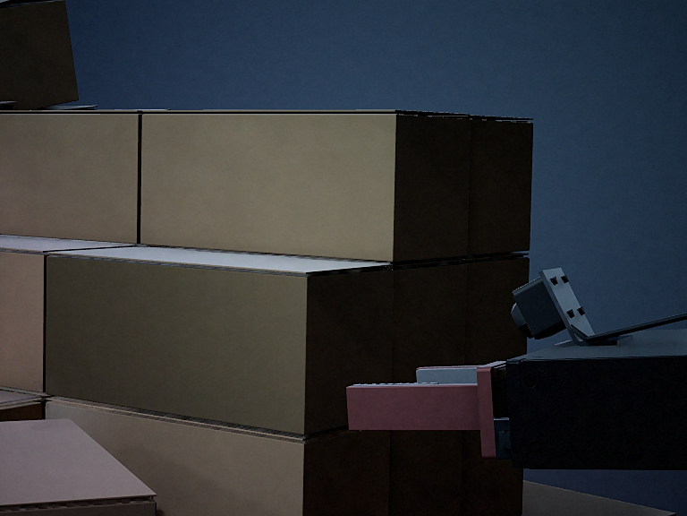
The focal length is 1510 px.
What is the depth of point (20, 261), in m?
1.013
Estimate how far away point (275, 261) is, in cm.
95.2
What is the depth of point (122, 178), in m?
1.081
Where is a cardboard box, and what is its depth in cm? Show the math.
Position in the image: (222, 184)
Edges: (141, 182), (468, 186)
Size in the image = sqrt((468 - 141)^2 + (186 - 182)^2) = 327 px
Actual size: about 23.3 cm
Depth = focal length * actual size / size in the image = 1510 * 23.3 / 327 = 107.6 cm
